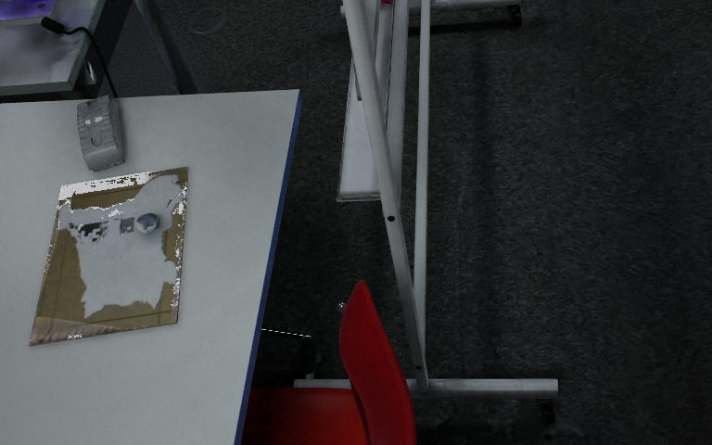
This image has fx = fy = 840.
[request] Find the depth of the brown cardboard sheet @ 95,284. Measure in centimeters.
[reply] 121
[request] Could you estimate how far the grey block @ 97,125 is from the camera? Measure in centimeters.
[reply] 134
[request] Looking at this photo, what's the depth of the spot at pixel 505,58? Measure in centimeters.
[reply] 245
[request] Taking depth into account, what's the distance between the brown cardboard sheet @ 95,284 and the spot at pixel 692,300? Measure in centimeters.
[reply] 132
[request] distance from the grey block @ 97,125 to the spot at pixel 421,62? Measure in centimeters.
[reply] 105
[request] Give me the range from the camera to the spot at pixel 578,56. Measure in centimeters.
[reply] 241
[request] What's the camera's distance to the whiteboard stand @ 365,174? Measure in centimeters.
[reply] 135
